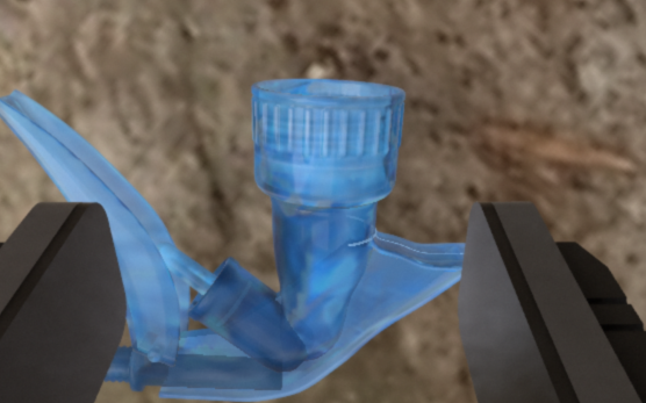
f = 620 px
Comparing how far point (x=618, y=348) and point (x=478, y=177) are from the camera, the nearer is point (x=618, y=348).
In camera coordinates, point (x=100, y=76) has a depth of 14 centimeters.
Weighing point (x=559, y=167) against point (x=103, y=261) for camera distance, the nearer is point (x=103, y=261).
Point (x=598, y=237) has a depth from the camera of 14 centimeters.
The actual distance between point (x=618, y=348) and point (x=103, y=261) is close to 6 centimeters.
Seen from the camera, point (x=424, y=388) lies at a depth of 14 centimeters.
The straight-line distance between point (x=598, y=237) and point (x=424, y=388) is 5 centimeters.
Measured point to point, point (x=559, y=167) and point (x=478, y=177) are 2 centimeters apart.
